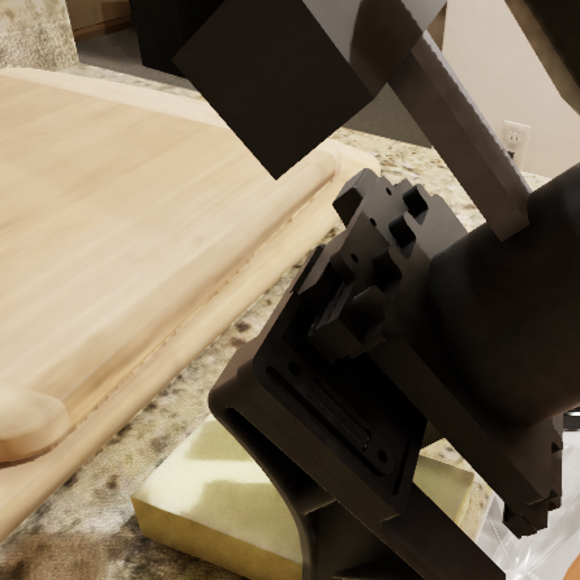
Prompt: What's the distance between point (256, 220) and point (545, 228) (cm)? Number only.
Response: 27.2

Prompt: How far back from the lens is point (381, 60) (cm)? Number only.
Response: 13.3

Prompt: Which one's further back, point (545, 228) or point (210, 506)?
Response: point (210, 506)

Prompt: Depth ordering question: point (55, 374) in front of point (275, 286) relative to the camera? Write 1 for yes and 0 for no.
Response: 1

Prompt: how far away is point (256, 220) from the camera in this shot
(in cm) Number only.
Response: 41.5

Prompt: For this image, determine the depth of point (67, 61). (in cm) Number only.
Response: 73.7

